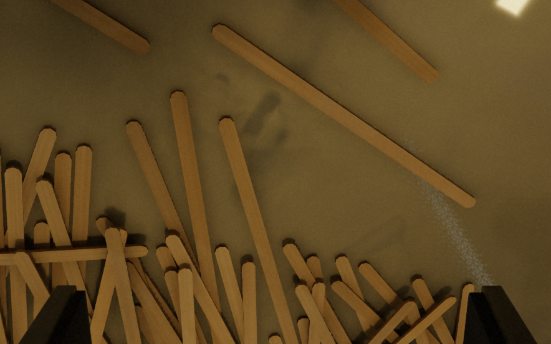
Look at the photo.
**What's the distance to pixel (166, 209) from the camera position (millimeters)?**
roughly 287 millimeters

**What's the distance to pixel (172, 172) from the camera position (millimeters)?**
roughly 280 millimeters

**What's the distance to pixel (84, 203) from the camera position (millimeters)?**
roughly 279 millimeters

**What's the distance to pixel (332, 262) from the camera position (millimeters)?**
roughly 322 millimeters

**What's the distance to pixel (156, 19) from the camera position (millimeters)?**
roughly 245 millimeters

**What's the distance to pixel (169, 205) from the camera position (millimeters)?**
roughly 286 millimeters

